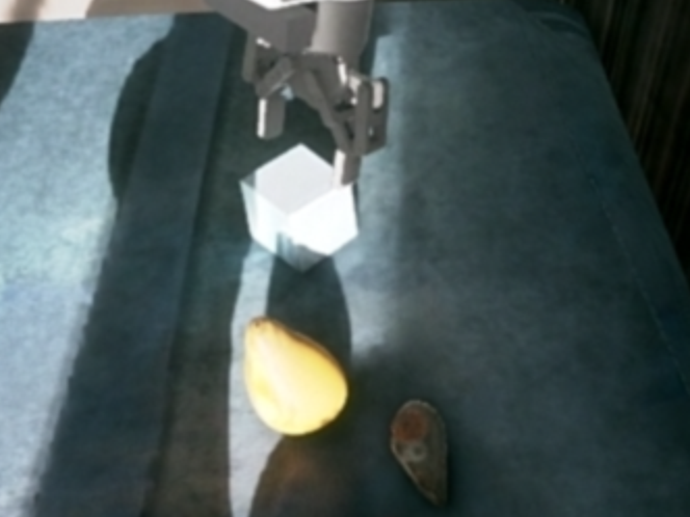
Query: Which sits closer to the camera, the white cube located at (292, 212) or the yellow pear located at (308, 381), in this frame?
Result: The yellow pear.
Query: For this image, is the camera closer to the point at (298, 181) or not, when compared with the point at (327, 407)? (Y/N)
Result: N.
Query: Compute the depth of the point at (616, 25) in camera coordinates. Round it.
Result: 104 cm.
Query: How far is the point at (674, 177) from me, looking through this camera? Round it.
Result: 99 cm.
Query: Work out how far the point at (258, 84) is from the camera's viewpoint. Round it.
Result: 78 cm.
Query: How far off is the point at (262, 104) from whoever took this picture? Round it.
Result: 79 cm.
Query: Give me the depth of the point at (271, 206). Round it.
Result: 79 cm.
